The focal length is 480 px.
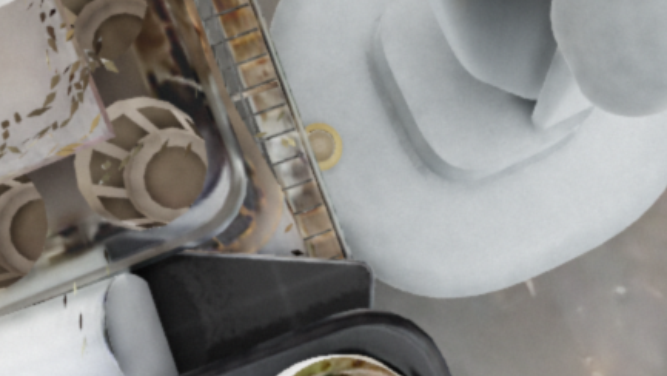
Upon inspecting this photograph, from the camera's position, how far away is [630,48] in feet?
0.403

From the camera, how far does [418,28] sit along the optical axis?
57.8cm

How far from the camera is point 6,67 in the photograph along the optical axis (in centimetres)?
21.3

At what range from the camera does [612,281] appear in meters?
0.855

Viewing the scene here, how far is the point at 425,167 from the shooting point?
0.623 meters

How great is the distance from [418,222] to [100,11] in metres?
0.428

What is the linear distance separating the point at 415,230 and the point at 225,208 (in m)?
0.406

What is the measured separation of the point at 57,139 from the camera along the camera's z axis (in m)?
0.208

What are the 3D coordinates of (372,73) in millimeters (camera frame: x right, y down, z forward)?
(53, -146, 646)

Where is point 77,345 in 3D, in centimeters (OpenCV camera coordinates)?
(-12.0, 7.5, 22.6)

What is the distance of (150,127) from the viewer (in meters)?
0.297

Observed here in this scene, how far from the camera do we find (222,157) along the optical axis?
0.841 ft

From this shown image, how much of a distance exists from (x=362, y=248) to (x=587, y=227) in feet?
0.988

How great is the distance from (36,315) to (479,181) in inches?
20.17

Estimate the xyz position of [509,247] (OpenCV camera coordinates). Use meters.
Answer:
(0.233, 0.080, 0.620)

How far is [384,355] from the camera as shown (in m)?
0.198

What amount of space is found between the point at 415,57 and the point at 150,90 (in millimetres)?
378
